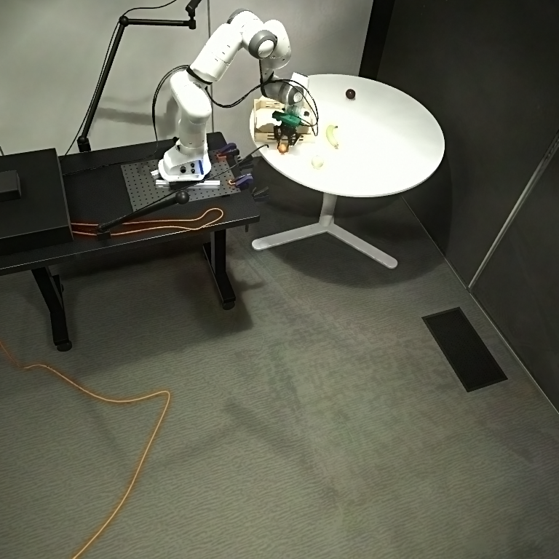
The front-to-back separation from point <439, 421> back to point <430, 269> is 2 feet.
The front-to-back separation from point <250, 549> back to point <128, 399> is 1 foot.
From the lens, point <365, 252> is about 10 feet away.
